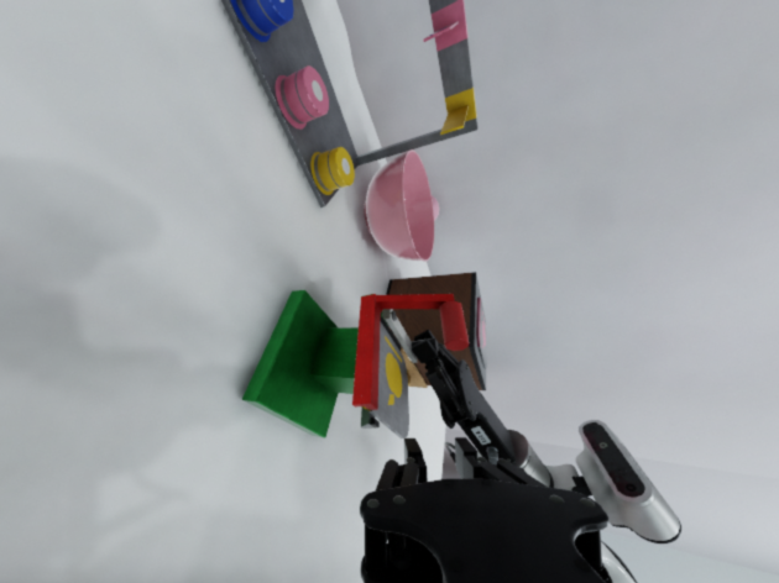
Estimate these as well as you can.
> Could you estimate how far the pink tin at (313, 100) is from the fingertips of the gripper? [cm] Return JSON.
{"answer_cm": 29.1}
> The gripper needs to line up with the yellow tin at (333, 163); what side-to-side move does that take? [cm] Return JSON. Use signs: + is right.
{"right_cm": -7.3}
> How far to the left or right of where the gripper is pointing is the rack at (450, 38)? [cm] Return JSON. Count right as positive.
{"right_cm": 3.9}
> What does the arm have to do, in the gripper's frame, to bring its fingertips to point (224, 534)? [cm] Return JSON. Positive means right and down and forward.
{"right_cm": -13.7, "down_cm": 6.4, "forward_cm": 2.2}
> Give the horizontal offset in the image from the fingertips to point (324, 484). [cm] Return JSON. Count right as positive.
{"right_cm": -8.3}
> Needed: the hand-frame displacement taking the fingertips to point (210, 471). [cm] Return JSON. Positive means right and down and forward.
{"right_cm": -14.3, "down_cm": 1.8, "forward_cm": 1.3}
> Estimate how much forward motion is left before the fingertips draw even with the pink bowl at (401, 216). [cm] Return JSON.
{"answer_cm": 15.6}
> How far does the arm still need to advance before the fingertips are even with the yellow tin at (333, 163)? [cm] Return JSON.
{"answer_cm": 9.4}
